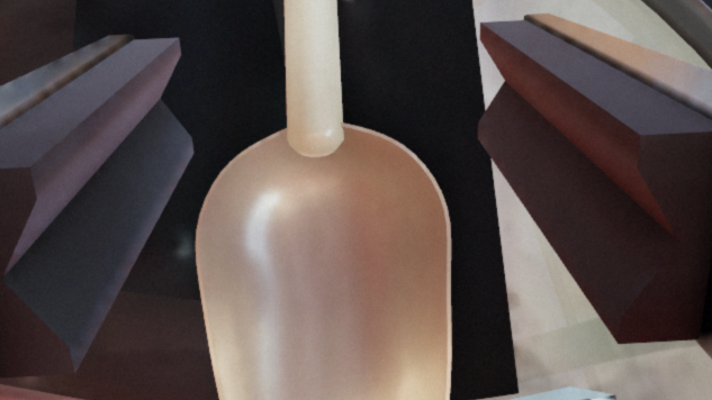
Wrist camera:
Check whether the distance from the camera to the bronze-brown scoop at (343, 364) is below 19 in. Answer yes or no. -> yes
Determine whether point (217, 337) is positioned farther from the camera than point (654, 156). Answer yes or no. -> yes
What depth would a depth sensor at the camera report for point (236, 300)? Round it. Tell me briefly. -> It's about 8 in away.
